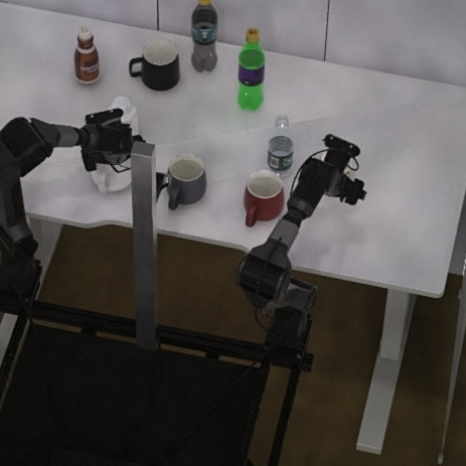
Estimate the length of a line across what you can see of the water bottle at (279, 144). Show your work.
True size ≈ 5.8 cm
Endpoints: (267, 144), (293, 146)
Apparent size = √((293 - 267)² + (146 - 144)²) = 26 px
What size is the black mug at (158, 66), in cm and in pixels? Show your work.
True size ≈ 11.3 cm
Endpoints: (142, 82), (177, 48)
Apparent size = √((177 - 142)² + (82 - 48)²) = 49 px
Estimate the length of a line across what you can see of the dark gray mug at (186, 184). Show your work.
True size ≈ 11.5 cm
Endpoints: (186, 153), (186, 205)
Apparent size = 205 - 153 = 52 px
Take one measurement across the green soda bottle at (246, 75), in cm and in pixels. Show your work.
True size ≈ 6.1 cm
Endpoints: (237, 75), (264, 76)
Apparent size = √((264 - 237)² + (76 - 75)²) = 27 px
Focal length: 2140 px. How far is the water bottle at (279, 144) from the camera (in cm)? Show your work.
Depth = focal length × true size / apparent size = 2140 × 5.8 / 26 = 477.4 cm
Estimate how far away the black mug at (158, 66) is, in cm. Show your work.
Depth = focal length × true size / apparent size = 2140 × 11.3 / 49 = 493.5 cm
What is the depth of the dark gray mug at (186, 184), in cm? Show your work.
Depth = focal length × true size / apparent size = 2140 × 11.5 / 52 = 473.3 cm
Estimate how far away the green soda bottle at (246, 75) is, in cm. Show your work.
Depth = focal length × true size / apparent size = 2140 × 6.1 / 27 = 483.5 cm
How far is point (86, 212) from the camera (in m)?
4.79
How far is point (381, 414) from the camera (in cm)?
532.0
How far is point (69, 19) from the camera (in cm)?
514.3
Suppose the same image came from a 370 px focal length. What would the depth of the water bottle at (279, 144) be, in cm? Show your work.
Depth = focal length × true size / apparent size = 370 × 5.8 / 26 = 82.5 cm
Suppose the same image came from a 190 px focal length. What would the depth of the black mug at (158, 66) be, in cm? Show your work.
Depth = focal length × true size / apparent size = 190 × 11.3 / 49 = 43.8 cm
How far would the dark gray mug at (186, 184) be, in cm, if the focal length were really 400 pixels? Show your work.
Depth = focal length × true size / apparent size = 400 × 11.5 / 52 = 88.5 cm
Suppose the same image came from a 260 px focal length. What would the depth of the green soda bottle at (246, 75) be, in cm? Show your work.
Depth = focal length × true size / apparent size = 260 × 6.1 / 27 = 58.7 cm
